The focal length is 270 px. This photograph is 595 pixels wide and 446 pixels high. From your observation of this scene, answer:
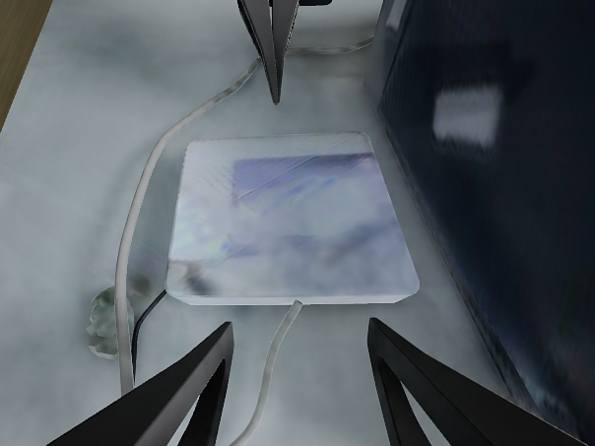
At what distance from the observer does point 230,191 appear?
0.17 meters

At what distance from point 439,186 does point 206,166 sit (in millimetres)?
156

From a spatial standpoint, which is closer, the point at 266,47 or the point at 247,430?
the point at 247,430

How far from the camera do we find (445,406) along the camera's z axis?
62 mm

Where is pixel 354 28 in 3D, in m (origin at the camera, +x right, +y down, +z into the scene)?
(0.069, -0.238, 0.325)

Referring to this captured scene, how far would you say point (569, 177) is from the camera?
0.338ft

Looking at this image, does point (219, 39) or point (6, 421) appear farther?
point (219, 39)

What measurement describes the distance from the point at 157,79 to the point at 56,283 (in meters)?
0.21

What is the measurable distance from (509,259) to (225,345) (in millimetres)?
140

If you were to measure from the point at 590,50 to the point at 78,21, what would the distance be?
46.8cm

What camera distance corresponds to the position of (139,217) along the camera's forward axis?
20.7 cm

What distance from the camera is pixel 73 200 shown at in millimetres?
212

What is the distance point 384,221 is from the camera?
0.17 meters

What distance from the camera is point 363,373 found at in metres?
0.17

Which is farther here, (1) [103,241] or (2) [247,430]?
(1) [103,241]

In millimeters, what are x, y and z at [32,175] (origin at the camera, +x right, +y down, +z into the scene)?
(-222, -40, 221)

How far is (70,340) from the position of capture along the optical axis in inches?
6.63

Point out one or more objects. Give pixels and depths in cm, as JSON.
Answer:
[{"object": "white box", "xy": [242, 222], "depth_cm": 16.5}]
